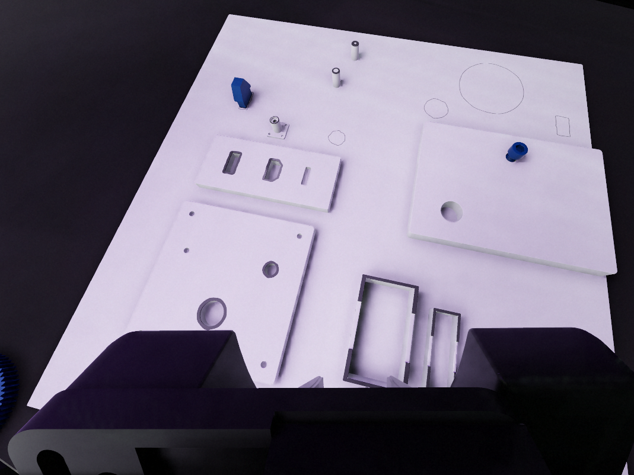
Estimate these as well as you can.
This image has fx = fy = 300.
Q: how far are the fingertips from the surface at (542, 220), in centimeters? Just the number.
18.6

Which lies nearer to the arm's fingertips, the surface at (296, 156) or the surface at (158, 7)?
surface at (296, 156)

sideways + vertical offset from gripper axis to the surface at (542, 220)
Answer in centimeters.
right by 14.5, then up by 3.9

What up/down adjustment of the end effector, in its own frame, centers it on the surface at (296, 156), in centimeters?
up by 8.1

